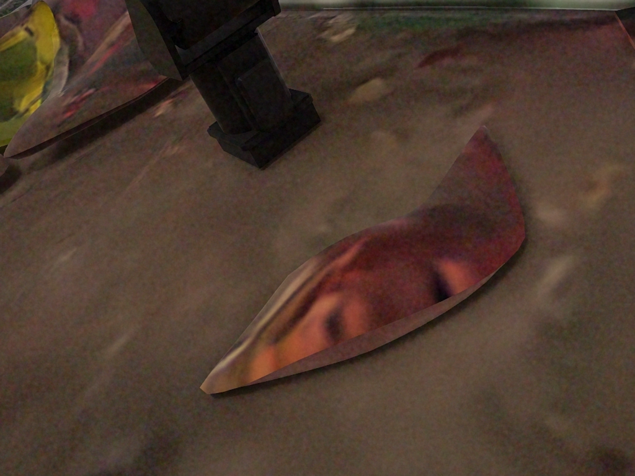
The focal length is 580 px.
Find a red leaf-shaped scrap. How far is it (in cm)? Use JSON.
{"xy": [327, 319], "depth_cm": 22.8}
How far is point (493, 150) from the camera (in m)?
0.299
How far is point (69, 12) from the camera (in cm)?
84.7
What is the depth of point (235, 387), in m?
0.251
